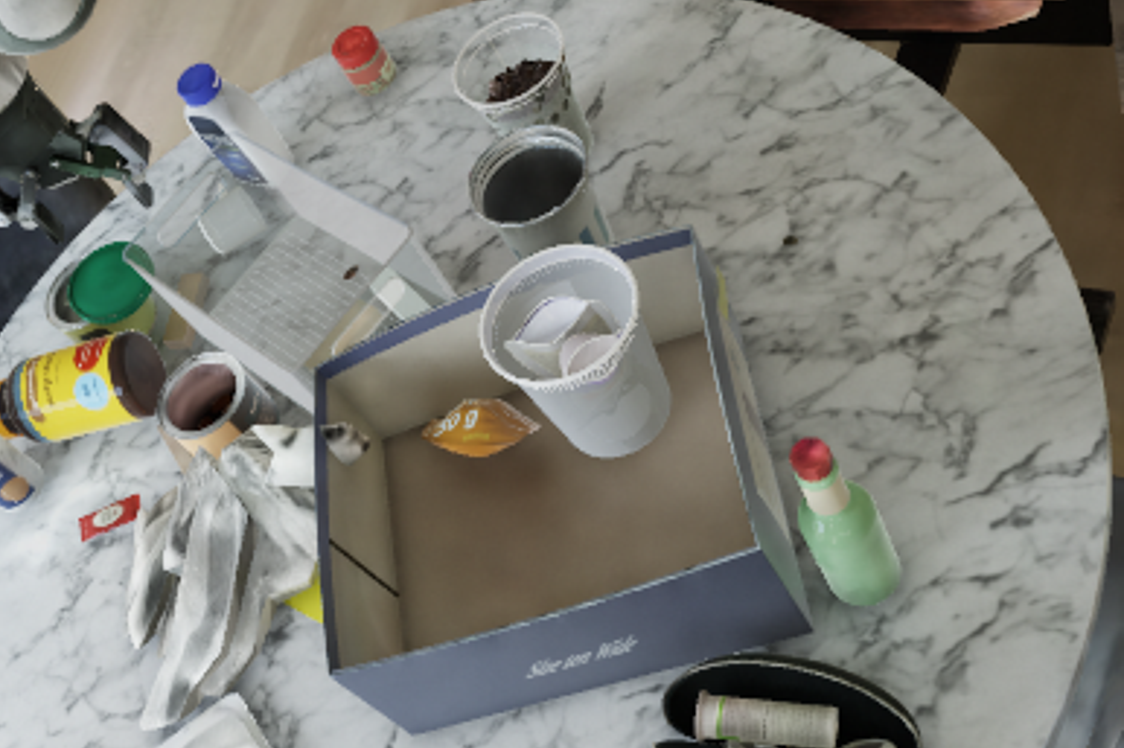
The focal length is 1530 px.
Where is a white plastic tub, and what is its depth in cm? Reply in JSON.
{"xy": [610, 420], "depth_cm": 110.6}
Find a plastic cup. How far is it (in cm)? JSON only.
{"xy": [473, 71], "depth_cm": 128.6}
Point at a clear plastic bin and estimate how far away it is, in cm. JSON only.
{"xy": [286, 260], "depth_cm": 141.8}
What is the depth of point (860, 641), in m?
1.011
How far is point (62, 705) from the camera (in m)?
1.281
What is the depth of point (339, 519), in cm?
113.3
